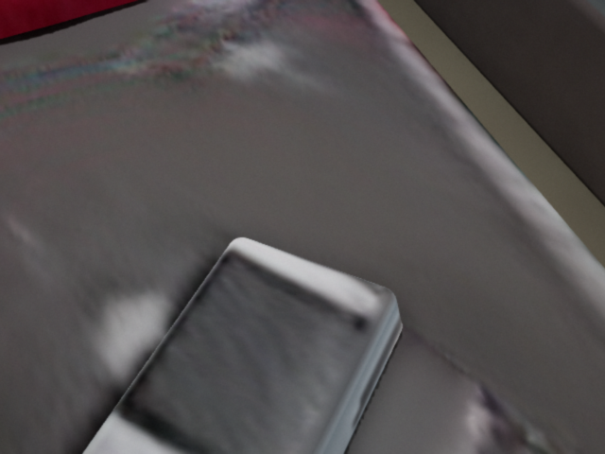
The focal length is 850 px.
nearer of pixel column 273, row 439 and pixel column 372, row 292	pixel column 273, row 439
est. distance pixel column 332, row 375 to pixel column 428, row 43 (cm)	126.0
pixel column 203, row 416 depth (cm)	18.1
